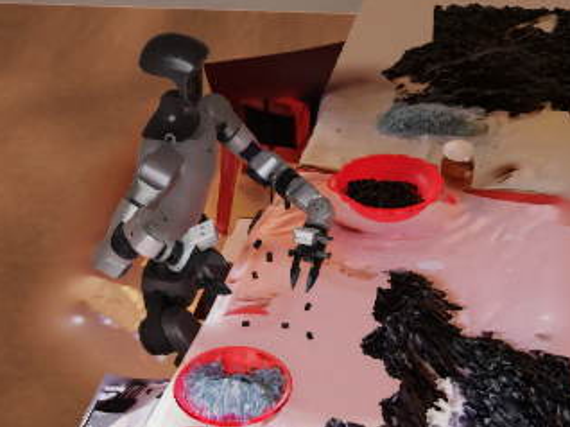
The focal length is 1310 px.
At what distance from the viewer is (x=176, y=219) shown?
2708mm

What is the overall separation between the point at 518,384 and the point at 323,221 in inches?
21.17

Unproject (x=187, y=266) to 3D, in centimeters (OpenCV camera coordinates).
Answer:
(-18.4, 10.0, 247.1)

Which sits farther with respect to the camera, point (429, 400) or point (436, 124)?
point (436, 124)

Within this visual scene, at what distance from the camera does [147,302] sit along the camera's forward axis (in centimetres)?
289.8

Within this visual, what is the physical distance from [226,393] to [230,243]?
3.490ft

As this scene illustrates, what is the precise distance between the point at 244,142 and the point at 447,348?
25.02 inches

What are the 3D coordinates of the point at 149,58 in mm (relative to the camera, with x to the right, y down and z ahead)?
(-266, -305, 2586)

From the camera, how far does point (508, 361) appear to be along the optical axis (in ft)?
8.461

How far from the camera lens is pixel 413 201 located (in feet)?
10.019

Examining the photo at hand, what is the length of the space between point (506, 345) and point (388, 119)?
0.915 meters

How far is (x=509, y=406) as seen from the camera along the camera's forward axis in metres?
2.471

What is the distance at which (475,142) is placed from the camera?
130.80 inches

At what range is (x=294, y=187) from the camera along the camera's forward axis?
282.5 centimetres

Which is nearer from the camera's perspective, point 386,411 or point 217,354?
point 386,411

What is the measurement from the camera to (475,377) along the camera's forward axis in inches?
101.45

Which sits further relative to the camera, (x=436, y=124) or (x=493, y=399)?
(x=436, y=124)

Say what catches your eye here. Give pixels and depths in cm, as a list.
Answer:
- red tray [241, 356]: 263.4 cm
